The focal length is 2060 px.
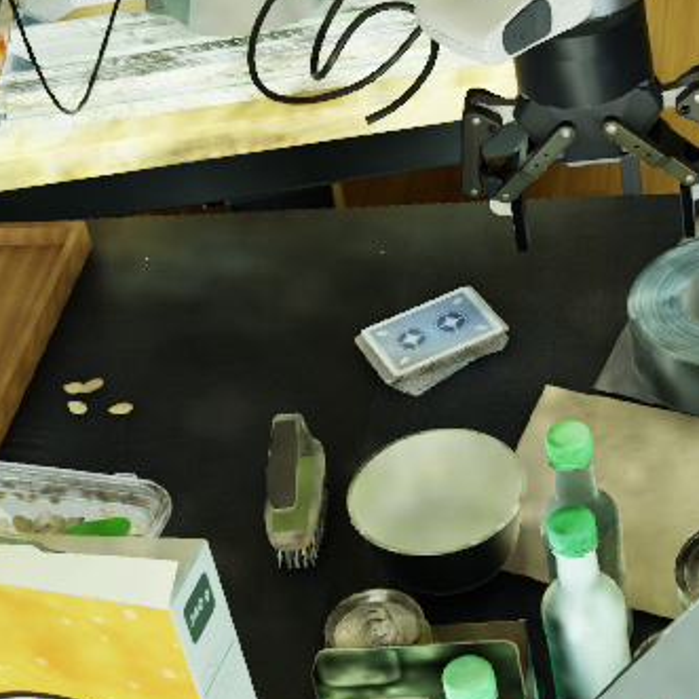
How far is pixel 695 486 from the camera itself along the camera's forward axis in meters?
1.353

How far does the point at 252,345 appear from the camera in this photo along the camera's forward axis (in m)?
1.555

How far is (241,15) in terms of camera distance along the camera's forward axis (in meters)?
1.698

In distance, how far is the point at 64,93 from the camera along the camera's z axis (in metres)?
1.731

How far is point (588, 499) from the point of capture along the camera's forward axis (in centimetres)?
119.1

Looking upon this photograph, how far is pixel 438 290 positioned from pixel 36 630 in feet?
2.093

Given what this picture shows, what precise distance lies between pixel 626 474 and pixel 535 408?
0.093m

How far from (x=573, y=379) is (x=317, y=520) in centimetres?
22.4

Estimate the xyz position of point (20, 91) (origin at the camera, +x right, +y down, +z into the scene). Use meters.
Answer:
(-0.277, -0.216, 1.736)

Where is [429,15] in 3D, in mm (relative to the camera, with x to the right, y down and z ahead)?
(42, -175, 1095)

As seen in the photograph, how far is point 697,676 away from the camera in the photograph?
1.036m

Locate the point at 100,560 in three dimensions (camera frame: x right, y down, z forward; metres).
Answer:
(-0.118, 0.100, 0.967)

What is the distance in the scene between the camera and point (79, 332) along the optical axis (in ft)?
5.266

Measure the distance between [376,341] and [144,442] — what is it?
0.185m

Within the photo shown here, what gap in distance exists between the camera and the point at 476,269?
62.12 inches

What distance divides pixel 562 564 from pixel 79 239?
0.665m

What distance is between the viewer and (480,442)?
52.49 inches
